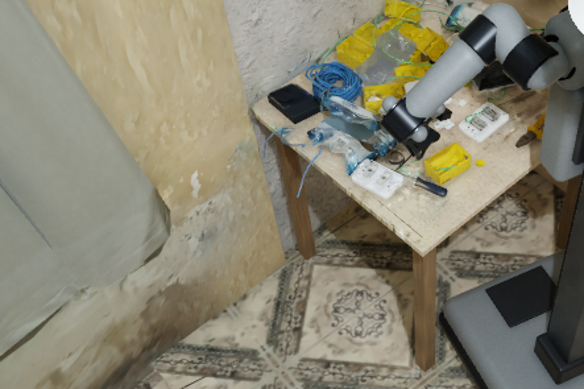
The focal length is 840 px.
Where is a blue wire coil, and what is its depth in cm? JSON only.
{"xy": [340, 73], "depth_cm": 239.1}
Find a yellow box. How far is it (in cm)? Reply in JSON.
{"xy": [443, 157], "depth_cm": 220.3}
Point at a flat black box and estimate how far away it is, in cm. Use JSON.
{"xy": [284, 98], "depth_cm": 238.4}
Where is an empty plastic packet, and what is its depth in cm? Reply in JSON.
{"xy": [400, 48], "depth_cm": 240.9}
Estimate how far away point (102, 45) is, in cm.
190.7
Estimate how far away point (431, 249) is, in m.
2.15
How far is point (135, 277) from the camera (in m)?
2.48
